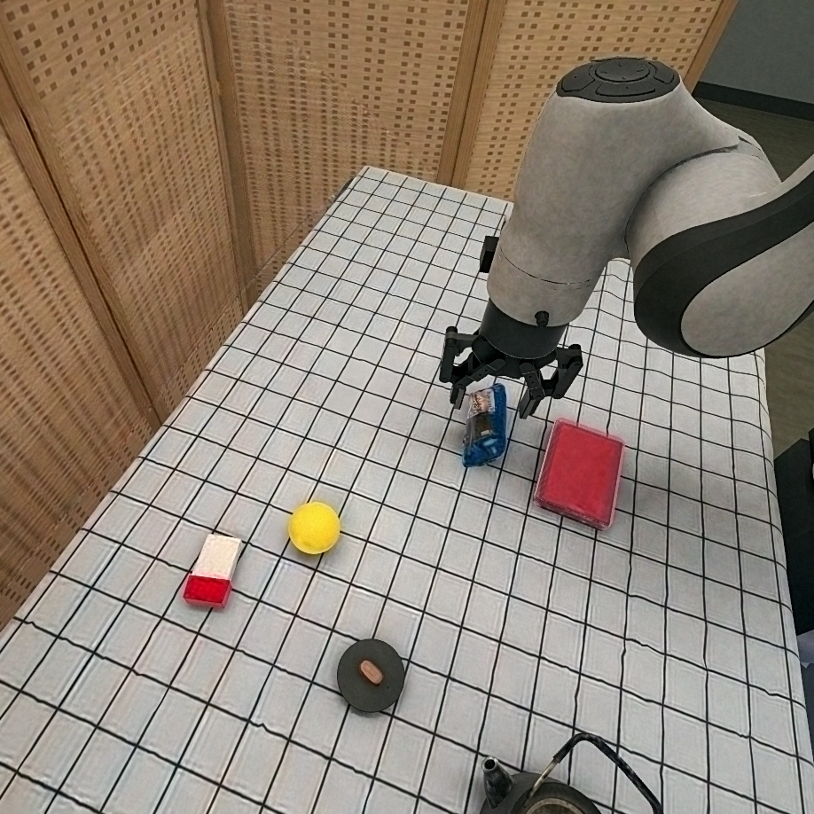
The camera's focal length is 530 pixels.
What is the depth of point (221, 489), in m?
0.578
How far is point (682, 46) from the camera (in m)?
1.059
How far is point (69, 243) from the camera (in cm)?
75.4
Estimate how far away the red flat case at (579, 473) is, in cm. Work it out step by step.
Real size ≈ 8.7 cm
Opposite edges: (541, 463), (618, 484)
Apparent size = sqrt((618 - 541)^2 + (484 - 463)^2) = 80 px
Depth = focal length * real size / apparent size = 530 * 8.7 / 80 = 57.6 cm
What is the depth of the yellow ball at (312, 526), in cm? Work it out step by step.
Real size ≈ 5.0 cm
Opposite edges: (296, 509), (332, 546)
Apparent size = sqrt((332 - 296)^2 + (546 - 509)^2) = 52 px
Depth = focal length * real size / apparent size = 530 * 5.0 / 52 = 51.0 cm
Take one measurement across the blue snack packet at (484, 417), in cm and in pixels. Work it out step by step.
Real size ≈ 9.7 cm
Opposite edges: (484, 388), (484, 465)
Apparent size = 465 - 388 = 77 px
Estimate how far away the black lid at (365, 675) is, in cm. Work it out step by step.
Real size ≈ 6.0 cm
Opposite edges: (337, 675), (405, 675)
Apparent size = 405 - 337 = 68 px
Depth = focal length * real size / apparent size = 530 * 6.0 / 68 = 46.8 cm
